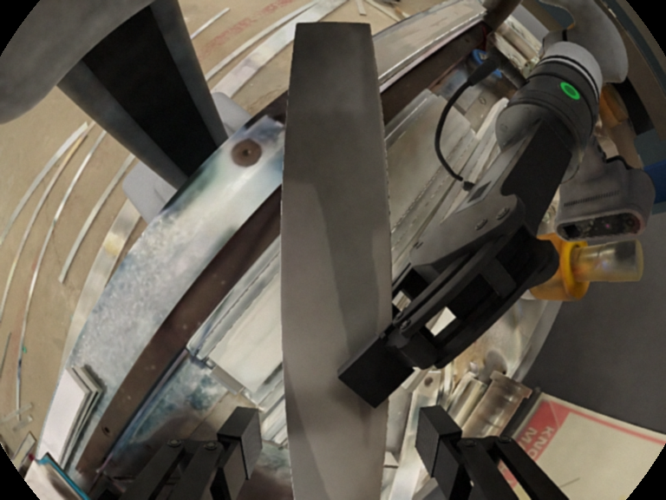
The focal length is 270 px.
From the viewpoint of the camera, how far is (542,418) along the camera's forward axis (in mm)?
205

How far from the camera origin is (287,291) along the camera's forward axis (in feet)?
0.29

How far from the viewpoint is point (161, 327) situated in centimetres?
19.7

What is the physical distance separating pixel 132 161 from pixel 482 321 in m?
1.40

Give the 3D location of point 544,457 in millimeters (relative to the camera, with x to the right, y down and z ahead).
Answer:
(237, 232, 163)

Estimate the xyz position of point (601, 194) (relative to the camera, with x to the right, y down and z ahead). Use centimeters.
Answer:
(18.9, -3.9, 11.5)

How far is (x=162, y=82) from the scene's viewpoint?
0.834 feet

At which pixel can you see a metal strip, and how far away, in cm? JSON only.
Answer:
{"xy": [402, 42], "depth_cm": 24.2}

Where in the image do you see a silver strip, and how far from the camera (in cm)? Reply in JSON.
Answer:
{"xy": [90, 153], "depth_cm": 90.8}

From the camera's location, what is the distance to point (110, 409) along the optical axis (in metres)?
0.17

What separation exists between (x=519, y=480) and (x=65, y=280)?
1605mm

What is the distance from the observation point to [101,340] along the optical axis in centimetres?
20.6

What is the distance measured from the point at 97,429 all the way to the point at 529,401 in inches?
21.05

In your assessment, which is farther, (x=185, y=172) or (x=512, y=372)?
(x=185, y=172)

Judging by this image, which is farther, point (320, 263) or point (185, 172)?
point (185, 172)

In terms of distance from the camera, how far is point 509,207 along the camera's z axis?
0.06m

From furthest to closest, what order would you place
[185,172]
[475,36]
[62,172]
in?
[62,172] > [185,172] > [475,36]

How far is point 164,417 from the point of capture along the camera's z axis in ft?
0.69

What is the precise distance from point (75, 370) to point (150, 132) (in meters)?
0.34
